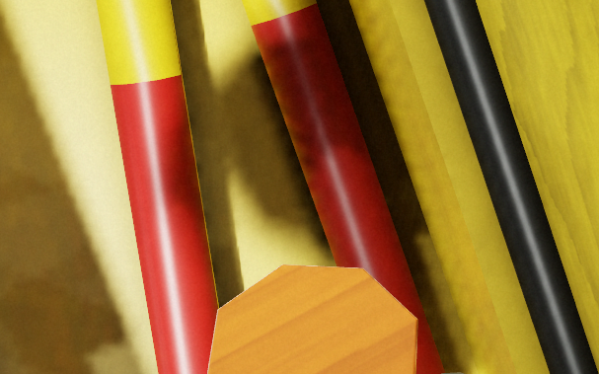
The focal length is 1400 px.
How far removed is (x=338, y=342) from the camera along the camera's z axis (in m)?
0.11

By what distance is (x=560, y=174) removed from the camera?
5.59 inches

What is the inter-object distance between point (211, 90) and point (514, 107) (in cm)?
7.8

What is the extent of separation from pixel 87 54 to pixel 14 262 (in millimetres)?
34

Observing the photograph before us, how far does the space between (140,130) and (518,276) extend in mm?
69

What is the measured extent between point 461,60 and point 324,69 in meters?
0.06

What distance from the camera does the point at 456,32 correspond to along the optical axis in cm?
14.6

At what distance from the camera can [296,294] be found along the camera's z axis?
11.3 cm

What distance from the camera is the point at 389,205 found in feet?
0.72

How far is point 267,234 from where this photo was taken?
21.9 cm

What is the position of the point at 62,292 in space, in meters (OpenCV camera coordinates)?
(-0.036, 0.016, 0.219)

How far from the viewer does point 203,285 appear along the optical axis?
20.6 cm

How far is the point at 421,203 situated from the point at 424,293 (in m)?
0.02

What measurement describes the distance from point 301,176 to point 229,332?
4.24 inches

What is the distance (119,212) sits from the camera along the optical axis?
0.714 ft

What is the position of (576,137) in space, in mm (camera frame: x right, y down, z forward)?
(27, -5, 135)

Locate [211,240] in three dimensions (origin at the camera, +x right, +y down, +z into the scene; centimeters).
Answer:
(-1.3, 0.8, 21.9)

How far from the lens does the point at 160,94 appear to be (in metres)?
0.20
